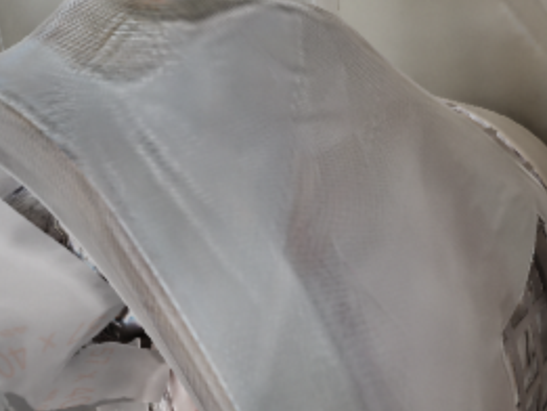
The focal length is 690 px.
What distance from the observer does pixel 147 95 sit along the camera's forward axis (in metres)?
0.159

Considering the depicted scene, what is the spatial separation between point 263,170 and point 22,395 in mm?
109

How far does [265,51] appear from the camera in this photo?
18.8 centimetres

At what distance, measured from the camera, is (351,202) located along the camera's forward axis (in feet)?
0.579

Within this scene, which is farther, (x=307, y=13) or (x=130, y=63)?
(x=307, y=13)

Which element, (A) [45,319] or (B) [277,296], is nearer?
(B) [277,296]

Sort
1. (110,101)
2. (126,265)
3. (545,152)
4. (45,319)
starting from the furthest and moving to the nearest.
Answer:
(545,152), (45,319), (110,101), (126,265)

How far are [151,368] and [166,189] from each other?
99 mm

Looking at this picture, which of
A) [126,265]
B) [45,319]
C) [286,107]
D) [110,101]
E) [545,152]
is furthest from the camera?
[545,152]

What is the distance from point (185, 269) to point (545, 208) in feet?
0.569

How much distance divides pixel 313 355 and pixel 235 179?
0.042 meters

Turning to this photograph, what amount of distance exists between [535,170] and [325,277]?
18.1 cm

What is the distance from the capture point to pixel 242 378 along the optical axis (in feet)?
0.407

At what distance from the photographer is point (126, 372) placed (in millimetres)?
219

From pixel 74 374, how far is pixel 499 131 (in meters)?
0.211

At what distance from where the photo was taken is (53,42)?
6.93 inches

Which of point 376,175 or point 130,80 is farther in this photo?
point 376,175

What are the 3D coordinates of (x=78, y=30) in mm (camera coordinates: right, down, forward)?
(-46, -41, 174)

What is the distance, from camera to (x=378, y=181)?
0.624 feet

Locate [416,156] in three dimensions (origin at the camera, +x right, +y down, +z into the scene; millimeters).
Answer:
(44, -15, 212)

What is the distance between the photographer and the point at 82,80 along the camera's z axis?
162mm

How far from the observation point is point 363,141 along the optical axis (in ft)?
0.647

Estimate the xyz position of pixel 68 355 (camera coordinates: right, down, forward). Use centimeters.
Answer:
(-6.2, 4.5, 20.9)
